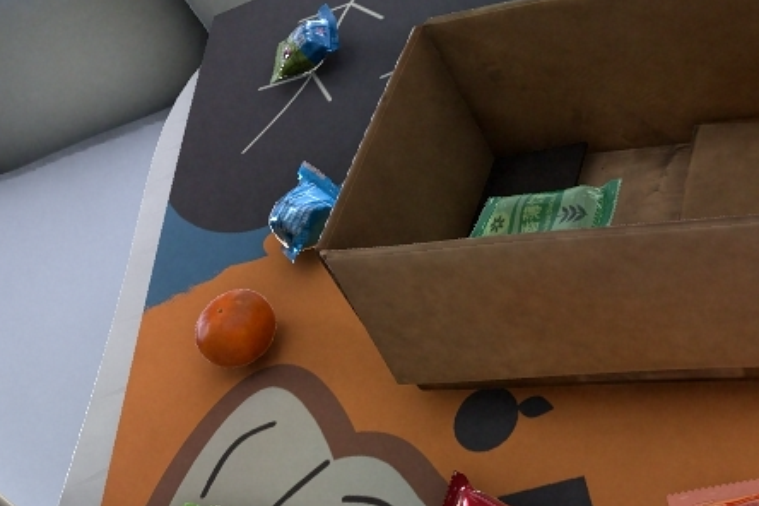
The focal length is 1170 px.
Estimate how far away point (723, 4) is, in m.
0.503
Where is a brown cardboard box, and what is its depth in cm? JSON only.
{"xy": [652, 58], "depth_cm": 53.7}
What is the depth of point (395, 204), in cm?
52.4
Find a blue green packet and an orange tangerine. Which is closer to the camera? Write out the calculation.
Blue green packet: at (323, 40), depth ~ 75.2 cm
Orange tangerine: at (241, 323), depth ~ 57.4 cm
Compare the depths: 57.4 < 75.2
Answer: orange tangerine
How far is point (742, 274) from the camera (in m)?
0.404
